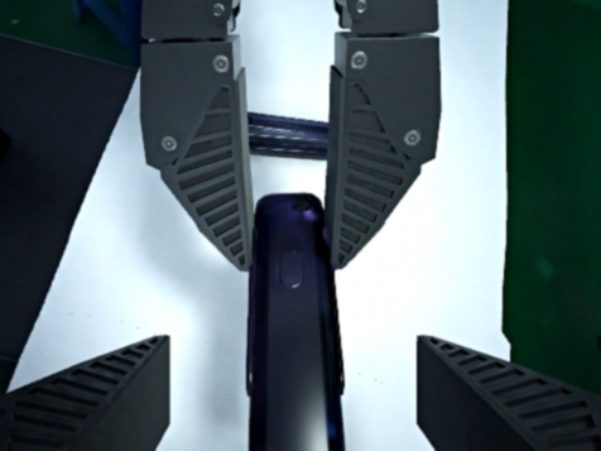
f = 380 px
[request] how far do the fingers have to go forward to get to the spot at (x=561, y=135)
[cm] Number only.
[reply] 25.6
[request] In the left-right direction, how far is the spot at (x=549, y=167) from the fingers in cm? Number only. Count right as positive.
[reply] 25.6
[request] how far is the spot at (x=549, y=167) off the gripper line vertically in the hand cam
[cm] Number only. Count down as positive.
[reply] -9.0
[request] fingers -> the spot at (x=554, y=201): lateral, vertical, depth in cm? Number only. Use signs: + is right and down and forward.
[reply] [25.2, -5.7, 22.9]
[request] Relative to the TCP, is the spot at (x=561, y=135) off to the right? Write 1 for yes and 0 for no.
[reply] 1
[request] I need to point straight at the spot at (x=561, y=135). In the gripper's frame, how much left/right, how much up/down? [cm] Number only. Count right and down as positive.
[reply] [27.7, -12.2]
